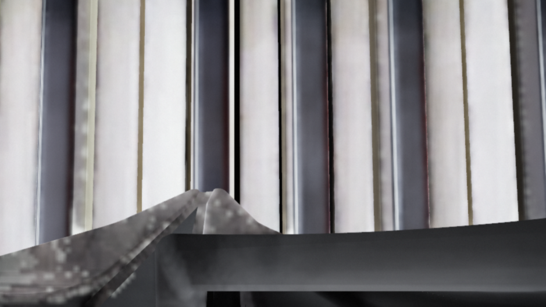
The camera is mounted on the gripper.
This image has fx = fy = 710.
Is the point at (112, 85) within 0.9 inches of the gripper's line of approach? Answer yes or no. No
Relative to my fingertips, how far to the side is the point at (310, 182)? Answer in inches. 0.9 inches to the right
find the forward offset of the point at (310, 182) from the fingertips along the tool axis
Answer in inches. 2.3 inches
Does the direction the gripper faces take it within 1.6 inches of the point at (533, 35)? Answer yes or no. No
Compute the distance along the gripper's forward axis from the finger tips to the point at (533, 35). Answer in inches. 3.6 inches
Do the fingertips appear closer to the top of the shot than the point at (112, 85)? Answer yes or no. No
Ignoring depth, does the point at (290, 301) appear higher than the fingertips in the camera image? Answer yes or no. No
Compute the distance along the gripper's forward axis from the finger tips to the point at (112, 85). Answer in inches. 3.4 inches
